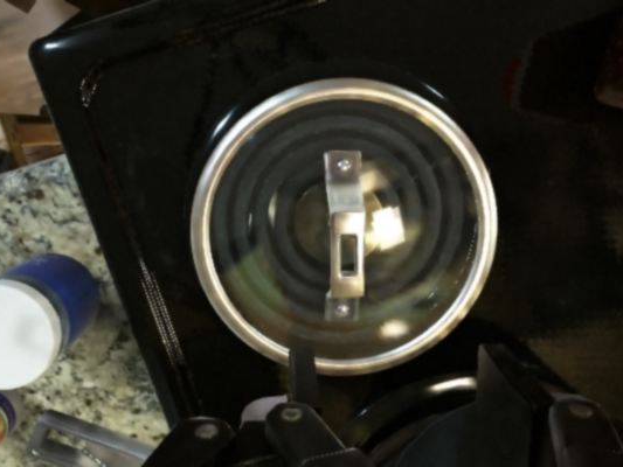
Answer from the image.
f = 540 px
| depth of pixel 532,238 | 339 mm |
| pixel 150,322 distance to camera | 332 mm |
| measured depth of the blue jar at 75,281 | 356 mm |
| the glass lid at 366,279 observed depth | 311 mm |
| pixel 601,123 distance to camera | 328 mm |
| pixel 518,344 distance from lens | 352 mm |
